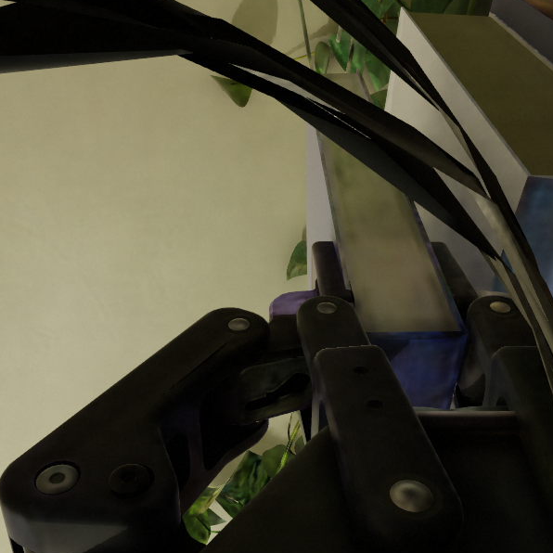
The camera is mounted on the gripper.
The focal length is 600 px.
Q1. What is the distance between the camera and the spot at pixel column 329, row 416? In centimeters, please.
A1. 9.0 cm

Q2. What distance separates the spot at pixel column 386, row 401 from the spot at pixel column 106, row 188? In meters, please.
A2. 0.579 m

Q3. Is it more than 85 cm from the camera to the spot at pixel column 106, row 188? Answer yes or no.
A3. no

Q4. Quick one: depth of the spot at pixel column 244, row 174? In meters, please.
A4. 0.619 m

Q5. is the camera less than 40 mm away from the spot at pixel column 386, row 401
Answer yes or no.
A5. no

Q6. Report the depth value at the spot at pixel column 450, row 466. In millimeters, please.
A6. 86 mm

